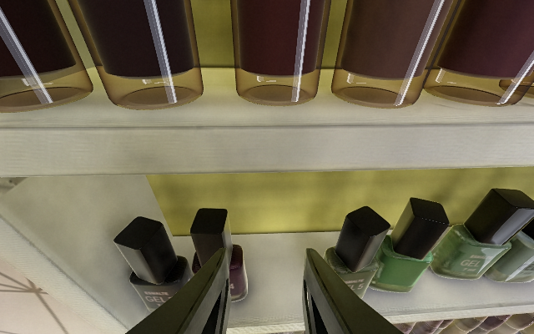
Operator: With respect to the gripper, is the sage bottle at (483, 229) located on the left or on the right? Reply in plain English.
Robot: Should be right.
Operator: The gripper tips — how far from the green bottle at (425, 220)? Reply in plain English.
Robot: The green bottle at (425, 220) is 3.6 inches away.
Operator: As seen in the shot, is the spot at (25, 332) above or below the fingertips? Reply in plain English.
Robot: The spot at (25, 332) appears below the fingertips in the shot.
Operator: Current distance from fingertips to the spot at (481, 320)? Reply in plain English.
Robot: The fingertips are 10.0 inches from the spot at (481, 320).
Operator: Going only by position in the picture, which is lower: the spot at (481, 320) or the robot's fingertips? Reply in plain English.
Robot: The spot at (481, 320) is lower in the picture.
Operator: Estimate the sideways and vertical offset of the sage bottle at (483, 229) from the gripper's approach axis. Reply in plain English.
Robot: The in-plane displacement from the gripper axis to the sage bottle at (483, 229) amounts to 5.7 inches right and 0.6 inches down.
